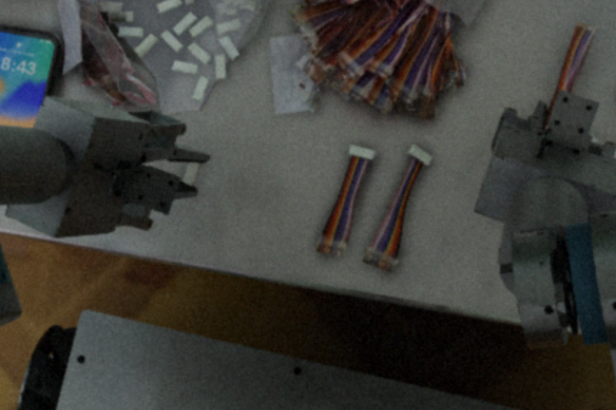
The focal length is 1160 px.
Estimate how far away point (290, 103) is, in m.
0.985
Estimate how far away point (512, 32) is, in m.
0.980
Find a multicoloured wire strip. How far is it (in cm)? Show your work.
Location: (330, 241)
Edge pixels: (330, 253), (355, 156)
Apparent size = sqrt((355 - 330)^2 + (253 - 156)^2) = 100 px
Physical size ≈ 8.4 cm
Distance from the camera = focal length * physical size / apparent size = 1160 * 8.4 / 100 = 97.4 cm
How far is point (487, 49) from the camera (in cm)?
98.0
